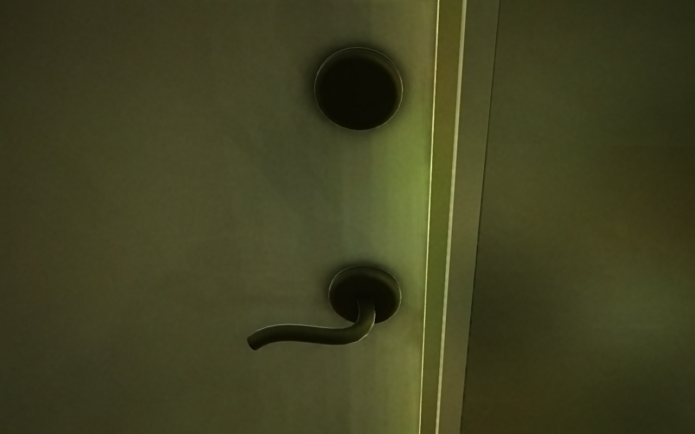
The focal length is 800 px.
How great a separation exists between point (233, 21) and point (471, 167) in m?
0.190

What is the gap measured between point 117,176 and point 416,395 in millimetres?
351

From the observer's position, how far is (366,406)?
792 millimetres

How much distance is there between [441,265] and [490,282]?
5.1cm

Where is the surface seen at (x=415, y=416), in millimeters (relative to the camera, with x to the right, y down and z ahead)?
(67, 198, 796)

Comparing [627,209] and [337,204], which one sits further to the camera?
[337,204]

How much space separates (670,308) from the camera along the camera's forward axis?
22.75 inches

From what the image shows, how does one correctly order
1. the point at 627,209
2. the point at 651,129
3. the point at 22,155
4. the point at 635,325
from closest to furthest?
the point at 651,129 < the point at 627,209 < the point at 635,325 < the point at 22,155

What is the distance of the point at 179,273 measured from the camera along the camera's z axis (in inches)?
27.53

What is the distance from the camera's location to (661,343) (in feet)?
1.969

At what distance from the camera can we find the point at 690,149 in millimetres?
494

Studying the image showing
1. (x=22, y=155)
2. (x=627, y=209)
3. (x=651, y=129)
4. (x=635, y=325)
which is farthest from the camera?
(x=22, y=155)

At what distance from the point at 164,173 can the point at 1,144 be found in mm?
128

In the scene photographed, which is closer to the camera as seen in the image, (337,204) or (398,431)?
(337,204)

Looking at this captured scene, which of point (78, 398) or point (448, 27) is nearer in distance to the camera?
point (448, 27)

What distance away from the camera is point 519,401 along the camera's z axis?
0.654 metres

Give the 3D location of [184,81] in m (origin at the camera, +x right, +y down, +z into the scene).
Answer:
(-0.117, -0.098, 0.580)

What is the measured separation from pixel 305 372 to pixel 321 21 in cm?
36.0

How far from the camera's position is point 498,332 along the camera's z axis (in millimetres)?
606

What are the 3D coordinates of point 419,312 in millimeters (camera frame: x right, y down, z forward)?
(63, 84, 706)

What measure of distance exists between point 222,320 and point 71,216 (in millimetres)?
163

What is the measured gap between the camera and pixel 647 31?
0.449 metres

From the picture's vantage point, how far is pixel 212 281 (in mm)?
702
